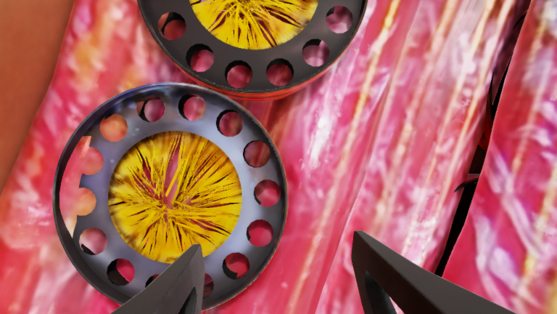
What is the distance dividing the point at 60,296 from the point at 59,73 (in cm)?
16.4

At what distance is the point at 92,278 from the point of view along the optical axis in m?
0.217

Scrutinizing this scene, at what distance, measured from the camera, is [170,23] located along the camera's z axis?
234 mm

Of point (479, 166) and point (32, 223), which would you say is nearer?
point (32, 223)

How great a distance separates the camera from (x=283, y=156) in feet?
0.764

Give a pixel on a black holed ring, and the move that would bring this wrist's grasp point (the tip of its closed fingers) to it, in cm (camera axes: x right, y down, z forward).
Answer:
(145, 269), offset (-9.8, 4.7, 10.9)

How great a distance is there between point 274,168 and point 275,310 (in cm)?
10.9

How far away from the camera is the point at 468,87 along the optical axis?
9.55 inches

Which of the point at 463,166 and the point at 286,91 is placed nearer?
the point at 286,91

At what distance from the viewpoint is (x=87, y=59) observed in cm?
22.0

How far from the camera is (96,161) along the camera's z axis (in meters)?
0.225

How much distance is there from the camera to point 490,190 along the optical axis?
210 mm

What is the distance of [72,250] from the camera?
217 millimetres

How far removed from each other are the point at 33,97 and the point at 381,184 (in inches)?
10.50

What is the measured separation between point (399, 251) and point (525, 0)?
0.753ft

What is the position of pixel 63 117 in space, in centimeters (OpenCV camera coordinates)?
(-15.5, -2.8, 21.8)

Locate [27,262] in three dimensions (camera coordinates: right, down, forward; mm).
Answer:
(-176, 74, 213)

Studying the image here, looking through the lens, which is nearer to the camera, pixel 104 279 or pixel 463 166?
pixel 104 279
